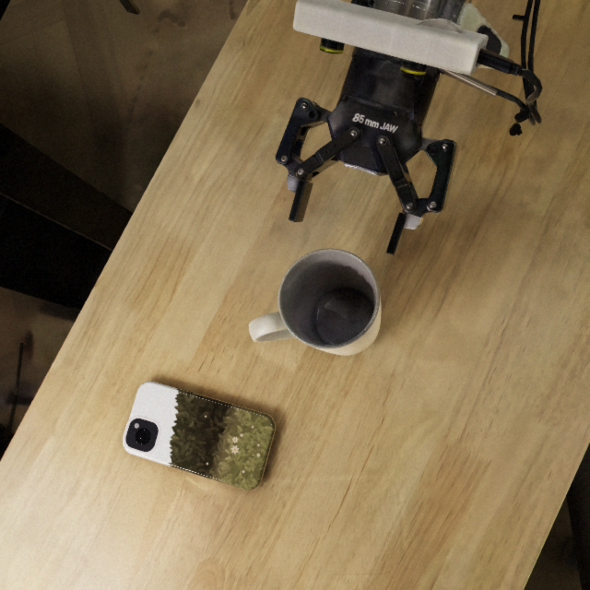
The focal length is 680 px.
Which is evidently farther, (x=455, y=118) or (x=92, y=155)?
(x=92, y=155)

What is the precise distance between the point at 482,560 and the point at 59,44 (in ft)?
4.881

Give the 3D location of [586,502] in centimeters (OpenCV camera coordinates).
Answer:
(35.0, 24.9, 81.9)

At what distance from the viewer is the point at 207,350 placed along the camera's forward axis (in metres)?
0.700

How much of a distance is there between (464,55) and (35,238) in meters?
0.939

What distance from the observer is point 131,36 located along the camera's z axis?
1.583 metres

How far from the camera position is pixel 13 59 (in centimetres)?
162.9

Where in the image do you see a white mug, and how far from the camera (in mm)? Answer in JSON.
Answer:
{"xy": [337, 288], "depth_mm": 675}

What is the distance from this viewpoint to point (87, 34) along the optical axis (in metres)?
1.605

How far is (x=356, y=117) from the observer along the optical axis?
0.566 m

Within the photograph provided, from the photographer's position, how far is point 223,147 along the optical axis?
0.740 metres

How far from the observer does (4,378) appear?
147.7cm

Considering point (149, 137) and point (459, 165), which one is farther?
point (149, 137)

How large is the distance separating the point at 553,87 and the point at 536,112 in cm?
17.2

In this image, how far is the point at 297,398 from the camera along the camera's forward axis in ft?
2.213

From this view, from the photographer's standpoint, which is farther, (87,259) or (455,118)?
(87,259)

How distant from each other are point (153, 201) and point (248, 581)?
0.401 m

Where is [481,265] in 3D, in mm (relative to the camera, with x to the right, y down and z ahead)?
(182, -28, 667)
